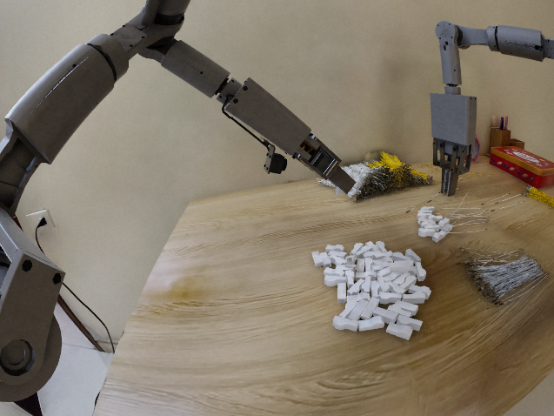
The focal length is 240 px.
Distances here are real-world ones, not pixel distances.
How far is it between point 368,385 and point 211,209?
1.583 feet

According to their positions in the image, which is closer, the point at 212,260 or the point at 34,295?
the point at 34,295

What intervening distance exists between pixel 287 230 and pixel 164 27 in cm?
35.6

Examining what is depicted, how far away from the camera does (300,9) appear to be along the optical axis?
442 mm

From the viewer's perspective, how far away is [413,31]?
1.521 feet

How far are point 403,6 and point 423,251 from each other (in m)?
0.626

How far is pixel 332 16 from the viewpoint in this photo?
451mm

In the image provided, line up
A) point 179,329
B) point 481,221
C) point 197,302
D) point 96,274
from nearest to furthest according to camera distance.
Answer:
point 179,329 < point 197,302 < point 481,221 < point 96,274

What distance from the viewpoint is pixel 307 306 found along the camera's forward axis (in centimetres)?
26.6

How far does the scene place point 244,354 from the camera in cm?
21.8

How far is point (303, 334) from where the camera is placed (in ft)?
0.761

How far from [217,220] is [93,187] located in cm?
44.7

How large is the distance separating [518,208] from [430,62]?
1.469 feet

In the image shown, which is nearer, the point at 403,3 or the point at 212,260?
the point at 212,260

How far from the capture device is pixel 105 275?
2.409ft

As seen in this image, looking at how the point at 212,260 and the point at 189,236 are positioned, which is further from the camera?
the point at 189,236

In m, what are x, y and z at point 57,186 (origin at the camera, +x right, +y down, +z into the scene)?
(-0.722, -0.070, 0.573)

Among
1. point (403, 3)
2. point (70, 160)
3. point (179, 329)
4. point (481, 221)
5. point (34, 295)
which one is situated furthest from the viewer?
point (70, 160)

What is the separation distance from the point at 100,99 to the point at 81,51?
4.6 cm

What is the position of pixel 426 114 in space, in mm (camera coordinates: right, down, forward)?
(425, -266, 568)

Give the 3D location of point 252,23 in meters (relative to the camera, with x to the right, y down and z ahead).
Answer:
(-0.057, -0.429, 0.453)

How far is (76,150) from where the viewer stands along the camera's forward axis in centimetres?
53.5

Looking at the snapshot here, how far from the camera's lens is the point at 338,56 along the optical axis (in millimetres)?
498
